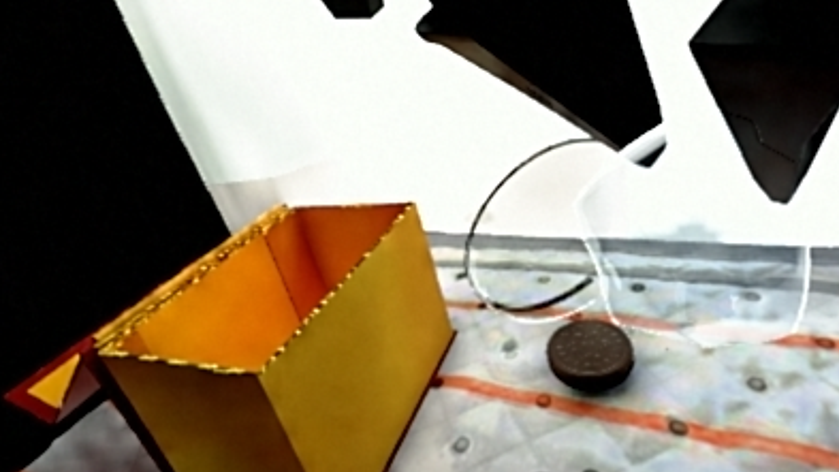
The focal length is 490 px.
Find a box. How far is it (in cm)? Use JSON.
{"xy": [336, 385], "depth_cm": 20.8}
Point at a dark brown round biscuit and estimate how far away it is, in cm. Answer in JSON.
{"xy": [581, 353], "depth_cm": 26.6}
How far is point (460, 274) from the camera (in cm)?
38.5
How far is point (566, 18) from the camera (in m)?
0.12
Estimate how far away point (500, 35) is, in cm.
10.7
